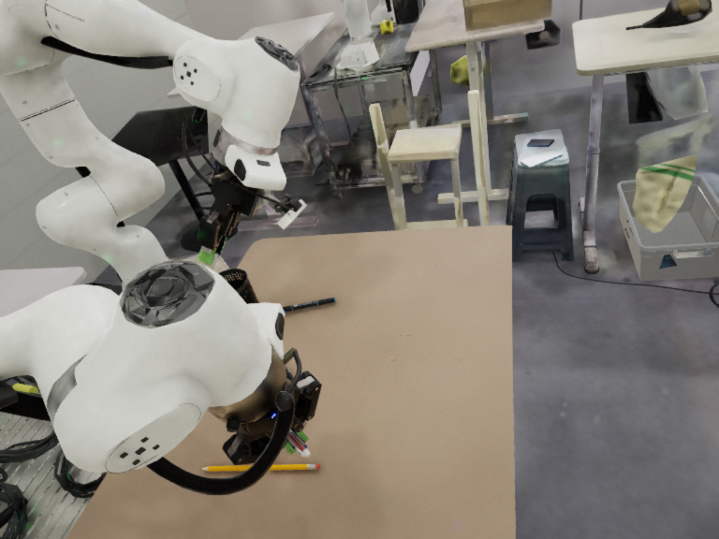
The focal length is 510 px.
- What is the depth value of the stool at (549, 180)? Use a full sentence.
- Measured from the camera, the stool at (549, 180) is 2.10 m away.
- Say the depth of the pale wooden furniture at (417, 145). Use a full sentence.
- The z-distance from the camera to the pale wooden furniture at (417, 145) is 1.94 m.
- Tell me the distance between the camera and the box at (650, 249). Use a full sentence.
- The range from the camera to the box at (650, 249) is 1.95 m.
